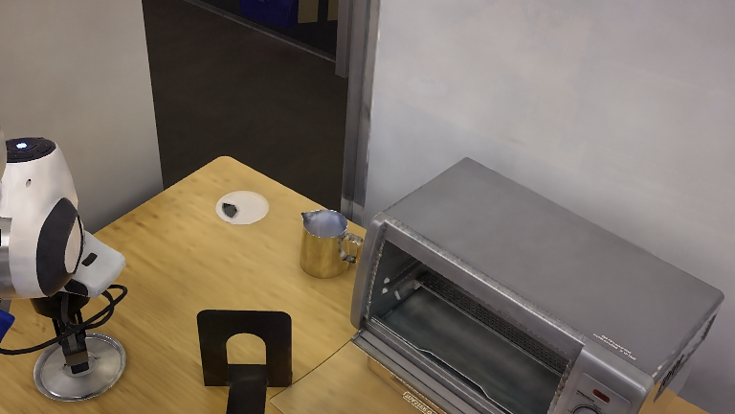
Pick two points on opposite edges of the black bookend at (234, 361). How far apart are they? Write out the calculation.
Actual size ~ 11.8 cm
Edges: (202, 362), (291, 360)
Apparent size = sqrt((291 - 202)**2 + (362 - 360)**2) = 89 px
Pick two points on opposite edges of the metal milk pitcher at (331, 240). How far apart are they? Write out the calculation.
Actual size ~ 10.7 cm
Edges: (331, 210), (331, 277)
Apparent size = 277 - 210 = 67 px
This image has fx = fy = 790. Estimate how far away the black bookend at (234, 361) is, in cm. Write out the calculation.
Distance = focal length * actual size / apparent size = 790 * 11.8 / 89 = 104.7 cm
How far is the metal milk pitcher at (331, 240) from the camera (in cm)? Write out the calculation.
Distance = focal length * actual size / apparent size = 790 * 10.7 / 67 = 126.2 cm
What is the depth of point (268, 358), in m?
1.037
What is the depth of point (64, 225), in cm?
82.2
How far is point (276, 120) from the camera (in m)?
2.935
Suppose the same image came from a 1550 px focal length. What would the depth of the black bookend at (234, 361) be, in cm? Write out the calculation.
Distance = focal length * actual size / apparent size = 1550 * 11.8 / 89 = 205.5 cm
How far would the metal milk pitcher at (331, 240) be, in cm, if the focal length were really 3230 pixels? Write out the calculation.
Distance = focal length * actual size / apparent size = 3230 * 10.7 / 67 = 515.8 cm
